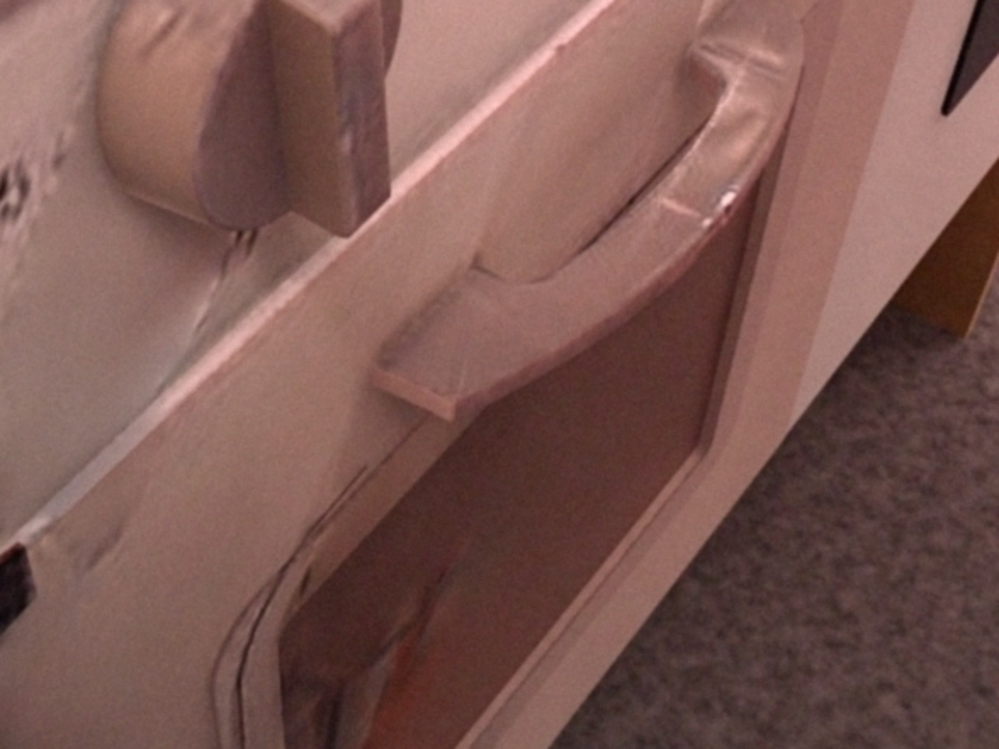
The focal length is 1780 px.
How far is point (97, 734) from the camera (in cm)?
27.0
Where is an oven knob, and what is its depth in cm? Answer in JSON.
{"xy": [204, 129], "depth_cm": 19.4}
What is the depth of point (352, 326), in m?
0.28
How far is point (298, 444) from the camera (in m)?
0.28
